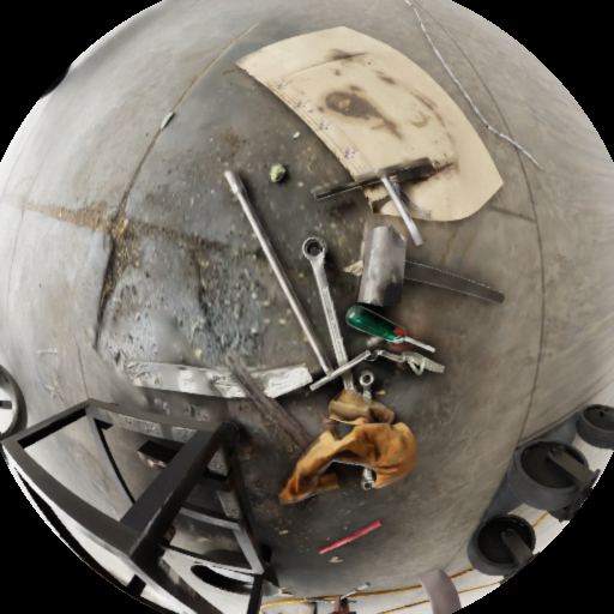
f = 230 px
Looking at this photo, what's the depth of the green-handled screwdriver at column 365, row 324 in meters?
about 0.261 m
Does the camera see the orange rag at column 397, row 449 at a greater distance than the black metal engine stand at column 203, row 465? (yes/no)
yes
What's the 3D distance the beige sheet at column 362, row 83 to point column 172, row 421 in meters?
about 0.582 m
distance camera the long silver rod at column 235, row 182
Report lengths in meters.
about 0.267 m
